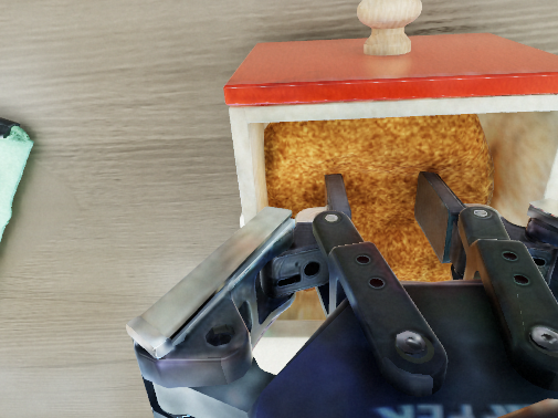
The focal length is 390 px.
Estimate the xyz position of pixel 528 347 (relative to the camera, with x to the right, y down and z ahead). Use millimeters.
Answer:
(45, 25, 69)

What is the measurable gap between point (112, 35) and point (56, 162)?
88 millimetres

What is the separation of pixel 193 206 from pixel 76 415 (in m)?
0.267

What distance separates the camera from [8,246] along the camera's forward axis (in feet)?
0.936

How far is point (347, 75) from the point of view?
123 mm

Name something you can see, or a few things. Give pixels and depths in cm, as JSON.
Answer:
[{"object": "wooden box", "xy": [397, 76], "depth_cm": 11.8}]

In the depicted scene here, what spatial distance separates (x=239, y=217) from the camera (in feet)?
0.853

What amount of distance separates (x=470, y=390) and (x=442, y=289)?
0.096ft

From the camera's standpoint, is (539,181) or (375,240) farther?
(375,240)

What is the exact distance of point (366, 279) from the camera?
0.291 ft

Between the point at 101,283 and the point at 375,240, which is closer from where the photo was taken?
the point at 375,240

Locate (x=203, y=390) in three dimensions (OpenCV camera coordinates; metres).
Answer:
(-0.015, 0.036, 0.080)

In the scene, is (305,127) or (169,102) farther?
(169,102)

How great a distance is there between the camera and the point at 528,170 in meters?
0.143

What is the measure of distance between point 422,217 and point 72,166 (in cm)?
20.9

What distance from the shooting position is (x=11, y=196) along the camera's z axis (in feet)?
0.832

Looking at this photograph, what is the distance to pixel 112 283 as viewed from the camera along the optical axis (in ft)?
0.974

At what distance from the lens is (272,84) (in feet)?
0.393
